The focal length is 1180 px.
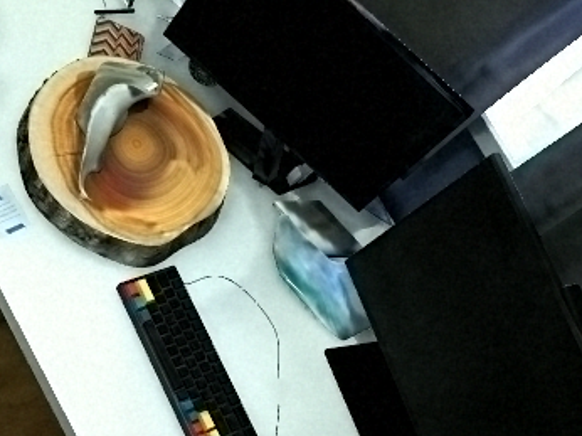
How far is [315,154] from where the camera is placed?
1.961 m

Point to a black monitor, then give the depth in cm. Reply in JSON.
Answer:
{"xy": [473, 394], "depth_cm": 178.5}

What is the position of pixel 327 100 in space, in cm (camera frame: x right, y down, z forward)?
(5.6, -18.4, 187.7)

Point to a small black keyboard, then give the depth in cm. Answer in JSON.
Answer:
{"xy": [192, 357], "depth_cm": 180.0}

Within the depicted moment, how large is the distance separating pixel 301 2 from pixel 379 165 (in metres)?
0.294

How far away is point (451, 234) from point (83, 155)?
56.5cm

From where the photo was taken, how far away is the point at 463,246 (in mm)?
1788

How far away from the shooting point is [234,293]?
1928mm

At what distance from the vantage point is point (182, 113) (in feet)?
6.419

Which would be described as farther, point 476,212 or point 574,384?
point 476,212

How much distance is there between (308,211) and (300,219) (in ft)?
0.089

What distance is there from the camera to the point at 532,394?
1709 millimetres

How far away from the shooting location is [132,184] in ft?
6.066

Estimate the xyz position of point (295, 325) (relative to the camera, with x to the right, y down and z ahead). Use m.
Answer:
(0.007, 0.178, 1.958)

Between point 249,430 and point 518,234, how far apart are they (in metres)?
0.492

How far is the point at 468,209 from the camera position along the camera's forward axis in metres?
1.778

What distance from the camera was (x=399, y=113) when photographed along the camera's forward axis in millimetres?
1824
